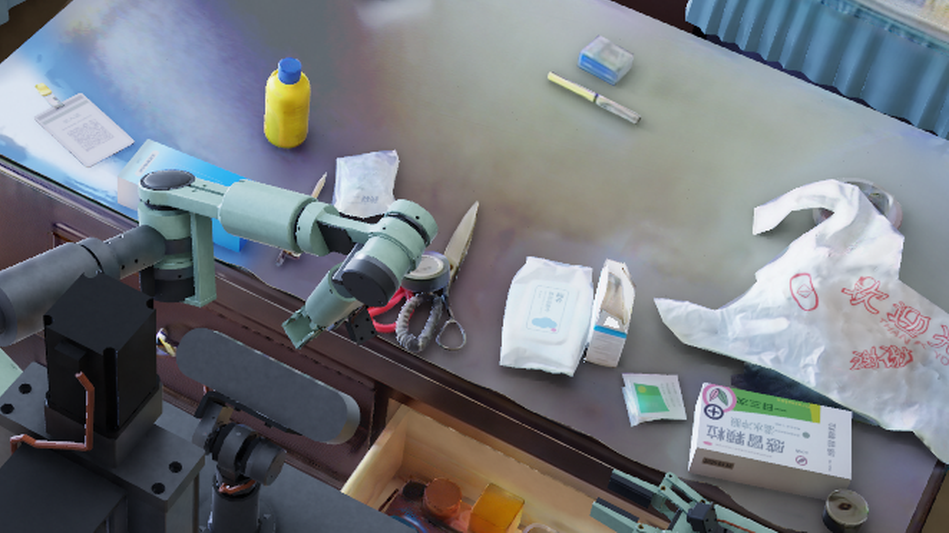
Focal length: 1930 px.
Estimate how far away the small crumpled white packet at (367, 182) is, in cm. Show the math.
True size ≈ 7.6 cm
Edges: (335, 180), (393, 185)
Size in pixels = sqrt((393 - 335)^2 + (185 - 180)^2) = 58 px
Distance from the camera = focal length * true size / size in pixels = 1930 * 7.6 / 58 = 252.9 cm
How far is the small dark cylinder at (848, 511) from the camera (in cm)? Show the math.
True size ≈ 5.1 cm
Edges: (822, 511), (868, 511)
Size in pixels = 868 - 822 = 46 px
Distance from the camera = focal length * true size / size in pixels = 1930 * 5.1 / 46 = 214.0 cm
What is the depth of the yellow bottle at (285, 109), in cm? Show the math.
True size ≈ 5.7 cm
Edges: (265, 108), (309, 111)
Size in pixels = sqrt((309 - 265)^2 + (111 - 108)^2) = 44 px
Distance from the camera = focal length * true size / size in pixels = 1930 * 5.7 / 44 = 250.0 cm
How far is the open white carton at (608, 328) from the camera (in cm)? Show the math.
True size ≈ 12.7 cm
Edges: (601, 365), (621, 262)
Size in pixels = sqrt((621 - 601)^2 + (365 - 262)^2) = 105 px
Distance from the camera = focal length * true size / size in pixels = 1930 * 12.7 / 105 = 233.4 cm
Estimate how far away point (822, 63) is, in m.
3.141
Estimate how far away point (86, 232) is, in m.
2.548
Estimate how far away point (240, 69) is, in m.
2.655
